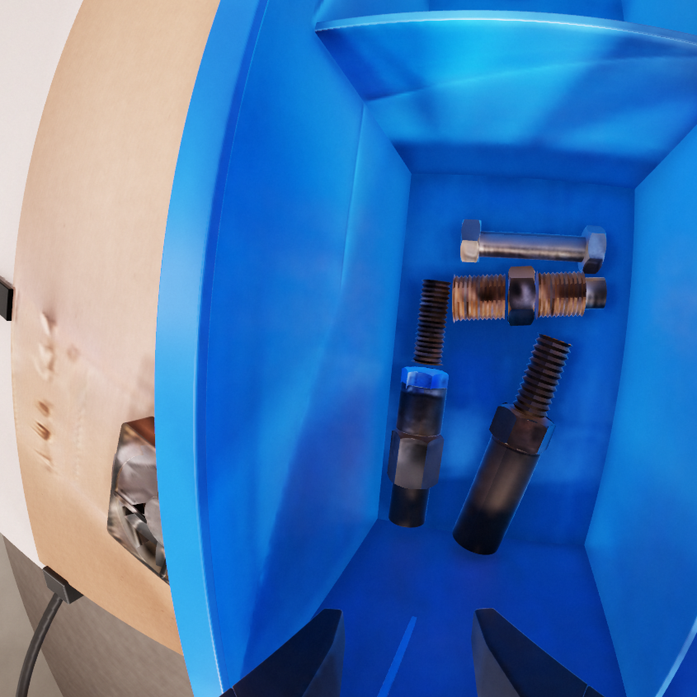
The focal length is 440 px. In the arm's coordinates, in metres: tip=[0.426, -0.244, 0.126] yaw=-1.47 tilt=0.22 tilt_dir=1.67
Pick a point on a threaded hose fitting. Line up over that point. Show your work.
Threaded hose fitting: at (522, 294)
Spot straight below the gripper: (459, 463)
Offset right in the picture ≈ 0.026 m
Offset up in the picture ≈ 0.076 m
Picture right, in the arm's axes = (cos(yaw), sin(yaw)) = (cos(-1.47), sin(-1.47)) = (0.101, -0.995)
Picture up, in the arm's axes = (-sin(yaw), cos(yaw)) = (0.995, 0.101)
Move = offset right × picture right + offset up × picture up = 0.026 × (0.101, -0.995) + 0.076 × (0.995, 0.101) = (0.078, -0.018) m
Goal = tip + move = (0.426, -0.244) + (0.078, -0.018) = (0.504, -0.262) m
Distance to move = √(0.078² + (-0.018)²) = 0.080 m
Already lined up (within 0.02 m)? 0.080 ≥ 0.02, so no
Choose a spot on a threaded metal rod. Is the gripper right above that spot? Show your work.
Threaded metal rod: at (409, 491)
Spot straight below the gripper: (459, 463)
Offset right in the picture ≈ -0.019 m
Offset up in the picture ≈ -0.007 m
Picture right, in the arm's axes = (cos(yaw), sin(yaw)) = (cos(-1.47), sin(-1.47)) = (0.101, -0.995)
Picture up, in the arm's axes = (-sin(yaw), cos(yaw)) = (0.995, 0.101)
Move = offset right × picture right + offset up × picture up = -0.019 × (0.101, -0.995) + (-0.007) × (0.995, 0.101) = (-0.009, 0.018) m
Goal = tip + move = (0.426, -0.244) + (-0.009, 0.018) = (0.417, -0.226) m
Distance to move = √((-0.009)² + 0.018²) = 0.02012 m
Lined up (within 0.02 m)? 0.02012 ≥ 0.02, so no
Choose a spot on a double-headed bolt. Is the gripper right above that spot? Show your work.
Double-headed bolt: at (569, 247)
Spot straight below the gripper: (459, 463)
Offset right in the picture ≈ 0.046 m
Offset up in the picture ≈ 0.096 m
Picture right, in the arm's axes = (cos(yaw), sin(yaw)) = (cos(-1.47), sin(-1.47)) = (0.101, -0.995)
Picture up, in the arm's axes = (-sin(yaw), cos(yaw)) = (0.995, 0.101)
Move = offset right × picture right + offset up × picture up = 0.046 × (0.101, -0.995) + 0.096 × (0.995, 0.101) = (0.100, -0.036) m
Goal = tip + move = (0.426, -0.244) + (0.100, -0.036) = (0.526, -0.280) m
Distance to move = √(0.100² + (-0.036)²) = 0.106 m
Lined up (within 0.02 m)? 0.106 ≥ 0.02, so no
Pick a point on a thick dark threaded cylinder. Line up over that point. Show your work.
Thick dark threaded cylinder: at (516, 433)
Spot straight below the gripper: (459, 463)
Offset right in the picture ≈ 0.024 m
Offset up in the picture ≈ 0.022 m
Picture right, in the arm's axes = (cos(yaw), sin(yaw)) = (cos(-1.47), sin(-1.47)) = (0.101, -0.995)
Picture up, in the arm's axes = (-sin(yaw), cos(yaw)) = (0.995, 0.101)
Move = offset right × picture right + offset up × picture up = 0.024 × (0.101, -0.995) + 0.022 × (0.995, 0.101) = (0.024, -0.022) m
Goal = tip + move = (0.426, -0.244) + (0.024, -0.022) = (0.450, -0.266) m
Distance to move = √(0.024² + (-0.022)²) = 0.033 m
Already lined up (within 0.02 m)? 0.033 ≥ 0.02, so no
